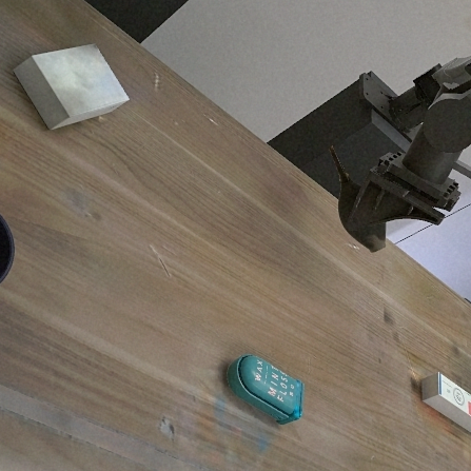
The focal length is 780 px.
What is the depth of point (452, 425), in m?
1.081
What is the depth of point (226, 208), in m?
0.915
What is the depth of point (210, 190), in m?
0.908
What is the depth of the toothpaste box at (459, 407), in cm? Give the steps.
Physical size ≈ 4.4 cm
Edge pixels: (452, 420), (469, 394)
Size in the image = √((469 − 452)² + (420 − 394)²) = 31 px
Depth = focal length × physical size ÷ size in the image = 780 × 4.4 ÷ 31 = 110.7 cm
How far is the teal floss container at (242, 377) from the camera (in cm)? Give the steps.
Physical size ≈ 8.2 cm
Edge pixels: (228, 365), (296, 405)
Size in the image = √((296 − 228)² + (405 − 365)²) = 79 px
Depth = focal length × physical size ÷ size in the image = 780 × 8.2 ÷ 79 = 81.0 cm
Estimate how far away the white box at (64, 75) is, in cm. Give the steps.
Physical size ≈ 7.5 cm
Edge pixels: (50, 51), (90, 117)
Size in the image = √((90 − 50)² + (117 − 51)²) = 77 px
Depth = focal length × physical size ÷ size in the image = 780 × 7.5 ÷ 77 = 76.0 cm
